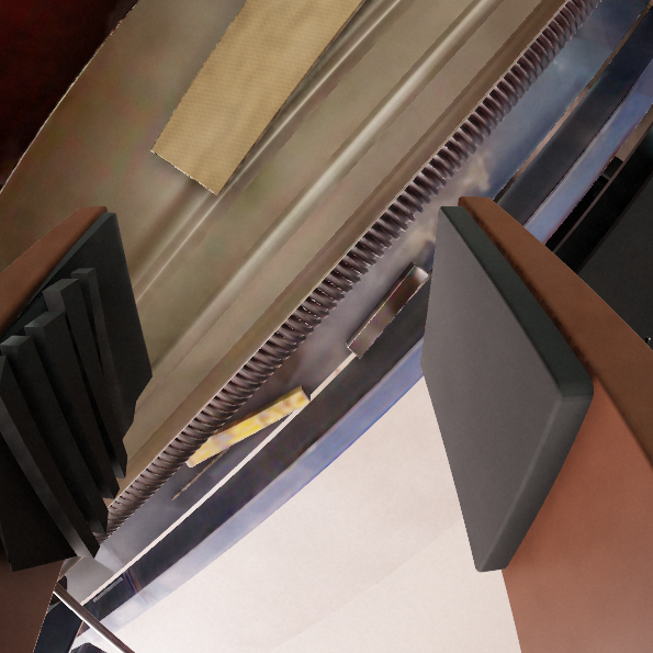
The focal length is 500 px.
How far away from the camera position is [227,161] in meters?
0.115

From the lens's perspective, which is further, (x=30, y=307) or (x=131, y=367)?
(x=131, y=367)

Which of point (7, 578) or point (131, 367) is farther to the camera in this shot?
point (131, 367)

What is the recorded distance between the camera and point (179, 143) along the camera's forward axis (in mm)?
113

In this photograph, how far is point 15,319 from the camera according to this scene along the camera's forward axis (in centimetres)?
3.8

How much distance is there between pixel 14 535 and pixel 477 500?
43 millimetres

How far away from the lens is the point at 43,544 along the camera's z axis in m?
0.038

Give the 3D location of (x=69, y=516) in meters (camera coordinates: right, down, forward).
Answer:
(-0.024, 0.019, 0.041)

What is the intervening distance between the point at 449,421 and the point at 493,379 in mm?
16

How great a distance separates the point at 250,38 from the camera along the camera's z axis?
10.6 centimetres

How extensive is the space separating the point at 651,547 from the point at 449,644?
173.1 centimetres

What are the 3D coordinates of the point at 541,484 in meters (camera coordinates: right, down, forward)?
(0.018, 0.013, 0.037)

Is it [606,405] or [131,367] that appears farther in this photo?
[131,367]

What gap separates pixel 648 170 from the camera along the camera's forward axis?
0.662 meters

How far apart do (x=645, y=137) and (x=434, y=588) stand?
1.219 metres

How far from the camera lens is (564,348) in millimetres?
35

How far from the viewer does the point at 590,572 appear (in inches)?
1.17

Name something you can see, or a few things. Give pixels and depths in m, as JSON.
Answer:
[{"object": "flat hand file", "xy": [207, 117], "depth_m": 0.112}]
